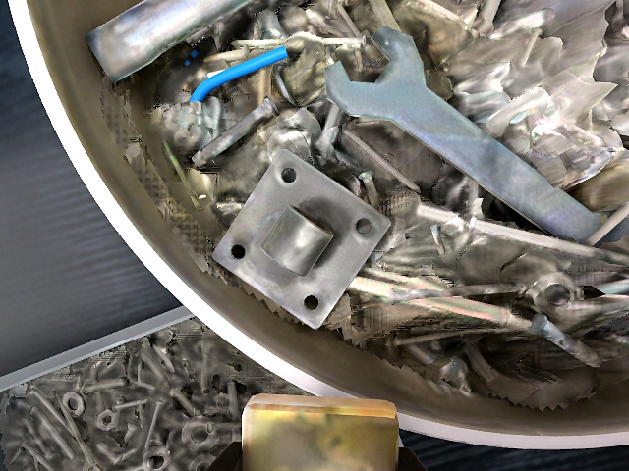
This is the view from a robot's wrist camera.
Where along the depth axis is the flat grey spanner at column 411, row 103, counting from the camera?
(a) 0.123 m (b) 0.247 m
a
how far away is the square grey bracket at column 309, row 254 from the flat grey spanner at column 411, row 103
(a) 0.047 m (b) 0.186 m (c) 0.117 m (d) 0.074 m
a
From the camera, how far is the square grey bracket at column 309, row 254?
(a) 0.047 m (b) 0.118 m (c) 0.074 m (d) 0.188 m
b
Guess how far the translucent plastic tub at column 42, row 366 is from the lens.
(a) 0.177 m (b) 0.026 m (c) 0.049 m (d) 0.093 m
a
Can you tell me which is farther away, the spot at pixel column 123, row 447 or the spot at pixel column 218, row 141?
(a) the spot at pixel column 218, row 141 (b) the spot at pixel column 123, row 447
b
Quick one: depth of the spot at pixel column 314, row 95?
(a) 0.531 m (b) 0.281 m (c) 0.148 m
c
What distance separates the translucent plastic tub at column 42, row 366 from the spot at pixel column 298, row 372?
(a) 0.043 m (b) 0.027 m (c) 0.068 m (d) 0.108 m
d
